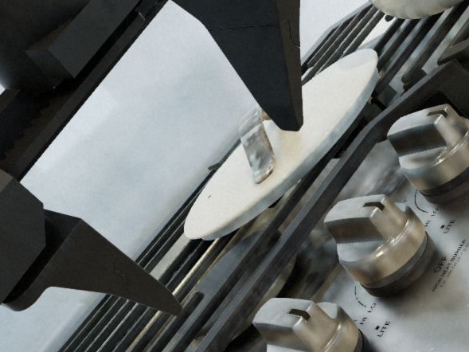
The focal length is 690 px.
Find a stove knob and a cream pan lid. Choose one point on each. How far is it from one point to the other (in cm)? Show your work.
Stove knob: pixel (381, 243), depth ~ 31.0 cm
Cream pan lid: pixel (220, 205), depth ~ 50.5 cm
Difference across the image ~ 8.9 cm
Depth difference = 50.5 - 31.0 = 19.5 cm
Total distance = sqrt(difference across the image**2 + depth difference**2) = sqrt(8.9**2 + 19.5**2) = 21.4 cm
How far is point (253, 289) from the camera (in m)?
0.368
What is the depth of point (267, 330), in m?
0.304
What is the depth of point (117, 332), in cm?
51.5
